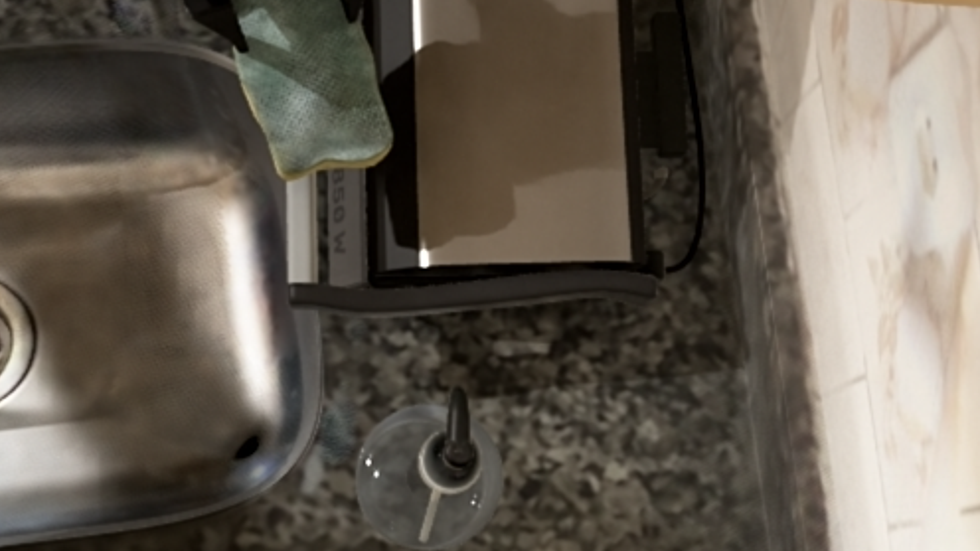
Operator: The clear soap bottle — how wide is it in reality?
Robot: 7.4 cm.
Operator: distance camera the clear soap bottle
Robot: 82.1 cm.
